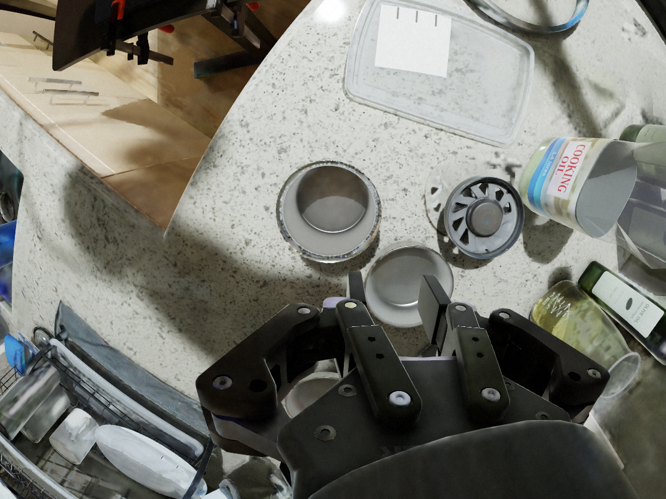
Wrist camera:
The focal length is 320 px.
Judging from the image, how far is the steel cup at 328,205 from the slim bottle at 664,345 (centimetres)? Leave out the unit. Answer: 45
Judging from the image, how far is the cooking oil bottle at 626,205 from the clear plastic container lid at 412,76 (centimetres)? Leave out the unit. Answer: 27
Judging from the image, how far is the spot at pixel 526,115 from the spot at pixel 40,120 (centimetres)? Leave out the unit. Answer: 86
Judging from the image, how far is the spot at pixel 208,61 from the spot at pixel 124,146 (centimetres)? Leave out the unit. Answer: 61
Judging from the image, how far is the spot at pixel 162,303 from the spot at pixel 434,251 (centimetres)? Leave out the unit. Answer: 40
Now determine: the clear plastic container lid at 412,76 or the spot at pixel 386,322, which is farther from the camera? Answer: spot at pixel 386,322
